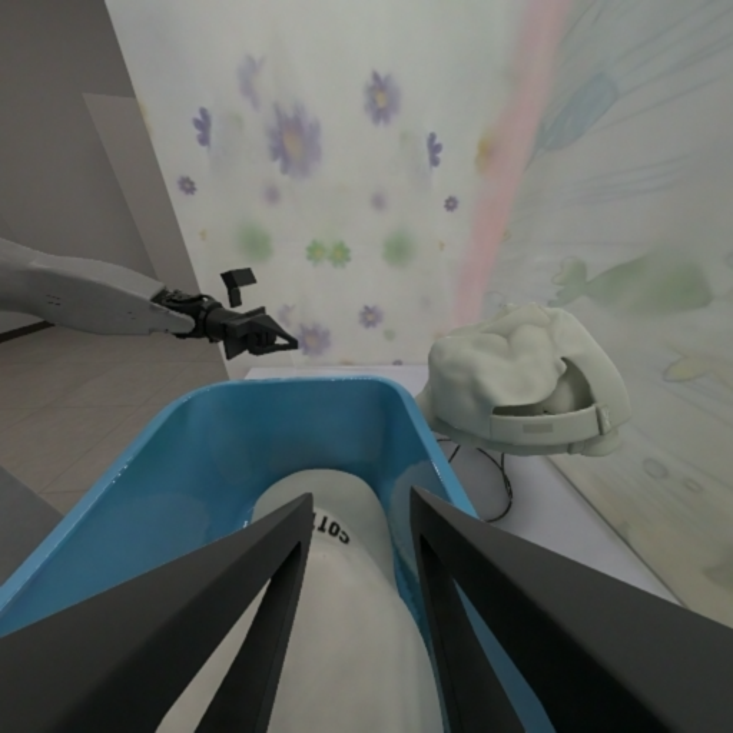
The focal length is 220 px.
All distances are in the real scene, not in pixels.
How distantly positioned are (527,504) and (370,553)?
257mm

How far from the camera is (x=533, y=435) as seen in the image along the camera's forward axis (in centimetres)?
14.8

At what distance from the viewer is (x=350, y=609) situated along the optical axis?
111 millimetres

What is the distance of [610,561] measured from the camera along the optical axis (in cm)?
25.9

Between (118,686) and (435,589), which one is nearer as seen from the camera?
(118,686)

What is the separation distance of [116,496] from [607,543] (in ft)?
1.62

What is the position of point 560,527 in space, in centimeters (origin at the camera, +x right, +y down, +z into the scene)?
(25.4, 21.0, 28.8)

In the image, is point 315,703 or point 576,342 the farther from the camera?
point 576,342

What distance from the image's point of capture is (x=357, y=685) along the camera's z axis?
9.4 cm

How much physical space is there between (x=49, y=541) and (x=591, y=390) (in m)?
0.32

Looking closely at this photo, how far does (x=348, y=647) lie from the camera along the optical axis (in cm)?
10.2

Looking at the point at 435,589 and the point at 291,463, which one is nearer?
the point at 435,589

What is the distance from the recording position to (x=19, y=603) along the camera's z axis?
0.09 meters

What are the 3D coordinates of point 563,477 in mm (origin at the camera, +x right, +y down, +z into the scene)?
(313, 176, 351)

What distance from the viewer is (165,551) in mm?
165

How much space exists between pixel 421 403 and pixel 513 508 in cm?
22.1

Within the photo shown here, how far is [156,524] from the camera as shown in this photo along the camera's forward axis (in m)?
0.16

